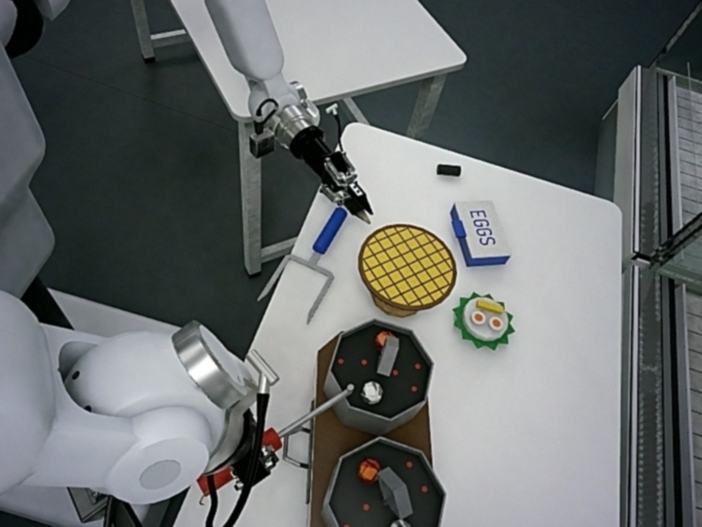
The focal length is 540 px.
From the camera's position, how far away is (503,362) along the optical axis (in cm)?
90.2

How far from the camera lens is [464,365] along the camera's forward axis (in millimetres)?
890

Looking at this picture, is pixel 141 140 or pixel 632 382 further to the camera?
pixel 141 140

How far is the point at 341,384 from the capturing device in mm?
704

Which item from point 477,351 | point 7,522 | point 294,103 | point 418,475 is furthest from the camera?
point 7,522

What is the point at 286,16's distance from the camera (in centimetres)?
131.6

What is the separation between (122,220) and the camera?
1.791 meters

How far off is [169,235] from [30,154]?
116.1 cm

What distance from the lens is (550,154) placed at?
2245 mm

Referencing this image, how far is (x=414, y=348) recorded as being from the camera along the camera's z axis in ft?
2.449

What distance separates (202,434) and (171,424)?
0.021m

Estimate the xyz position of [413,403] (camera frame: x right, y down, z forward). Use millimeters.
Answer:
(81, 182, 704)

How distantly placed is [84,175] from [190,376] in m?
1.793

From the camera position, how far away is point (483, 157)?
7.150 feet

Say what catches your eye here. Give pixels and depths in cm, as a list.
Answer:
- fork (321, 246): 94.5 cm
- round yellow disc (402, 257): 87.5 cm
- box (481, 241): 98.7 cm

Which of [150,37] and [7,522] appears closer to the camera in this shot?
[7,522]

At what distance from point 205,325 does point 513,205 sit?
984 millimetres

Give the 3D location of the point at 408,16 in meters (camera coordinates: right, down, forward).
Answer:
(0.145, -0.627, 1.384)
